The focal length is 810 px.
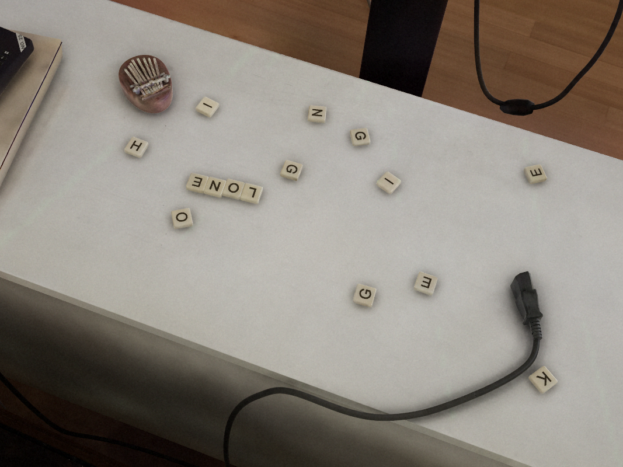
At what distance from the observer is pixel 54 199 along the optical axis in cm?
81.5

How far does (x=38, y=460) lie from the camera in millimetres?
1294

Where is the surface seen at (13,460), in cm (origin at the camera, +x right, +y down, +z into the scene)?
(-48.0, 36.6, 129.1)

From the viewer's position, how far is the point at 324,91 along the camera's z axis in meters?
0.899

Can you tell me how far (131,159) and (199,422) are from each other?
15.03 inches

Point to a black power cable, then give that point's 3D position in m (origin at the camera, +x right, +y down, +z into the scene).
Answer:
(518, 285), at (0.197, 0.050, 0.773)

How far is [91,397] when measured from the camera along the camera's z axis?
3.756 feet

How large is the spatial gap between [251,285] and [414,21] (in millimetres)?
518

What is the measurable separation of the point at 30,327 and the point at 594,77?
1305mm

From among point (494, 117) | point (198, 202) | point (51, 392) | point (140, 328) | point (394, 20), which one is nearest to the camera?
point (140, 328)

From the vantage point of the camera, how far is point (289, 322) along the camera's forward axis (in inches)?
30.08

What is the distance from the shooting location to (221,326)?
0.759 metres

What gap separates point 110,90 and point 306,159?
0.232 meters

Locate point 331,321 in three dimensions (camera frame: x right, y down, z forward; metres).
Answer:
(0.019, 0.083, 0.767)

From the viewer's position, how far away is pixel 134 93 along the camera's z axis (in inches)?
33.86

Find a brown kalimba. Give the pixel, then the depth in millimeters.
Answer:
(138, 79), 862 millimeters

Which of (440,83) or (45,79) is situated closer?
(45,79)

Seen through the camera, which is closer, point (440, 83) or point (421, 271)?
point (421, 271)

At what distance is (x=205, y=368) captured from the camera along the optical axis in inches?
32.88
